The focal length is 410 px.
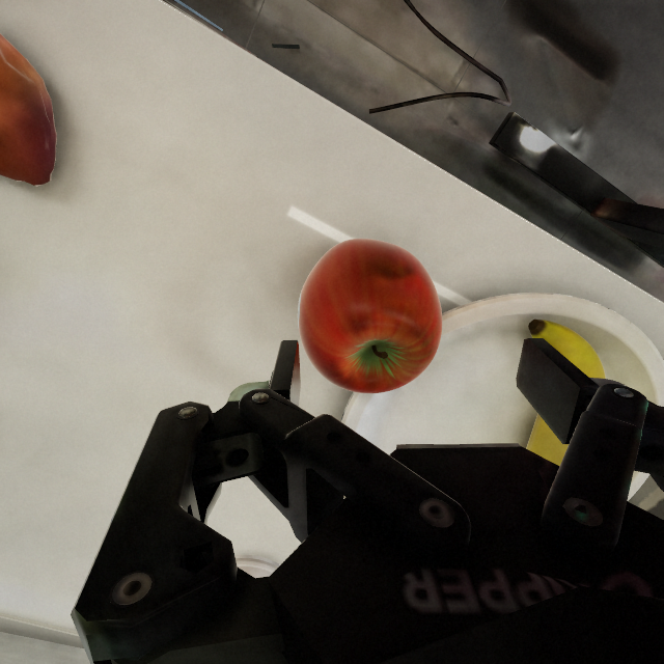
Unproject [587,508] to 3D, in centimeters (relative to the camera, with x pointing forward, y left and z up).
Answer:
(7.2, -4.5, -3.1)

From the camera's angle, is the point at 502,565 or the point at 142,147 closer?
the point at 502,565

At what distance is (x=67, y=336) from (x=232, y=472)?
0.198 meters

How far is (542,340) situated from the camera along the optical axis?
0.495 feet

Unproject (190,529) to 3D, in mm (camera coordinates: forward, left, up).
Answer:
(74, 25, -36)

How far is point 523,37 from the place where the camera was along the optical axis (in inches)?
36.54

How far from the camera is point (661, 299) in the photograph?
3.953 ft

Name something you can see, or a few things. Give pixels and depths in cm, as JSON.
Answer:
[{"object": "red apple", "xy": [388, 333], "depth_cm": 17.2}]

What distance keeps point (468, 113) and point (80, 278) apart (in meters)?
1.015

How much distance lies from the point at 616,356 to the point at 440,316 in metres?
0.147

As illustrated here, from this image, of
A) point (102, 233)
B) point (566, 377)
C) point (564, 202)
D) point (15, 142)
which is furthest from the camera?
point (564, 202)

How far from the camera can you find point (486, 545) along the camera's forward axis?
72 mm

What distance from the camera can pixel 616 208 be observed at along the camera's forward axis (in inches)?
35.28

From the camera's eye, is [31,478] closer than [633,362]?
No

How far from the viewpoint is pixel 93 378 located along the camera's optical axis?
264 mm

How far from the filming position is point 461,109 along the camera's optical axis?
38.65 inches

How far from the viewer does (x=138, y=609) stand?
0.200 feet
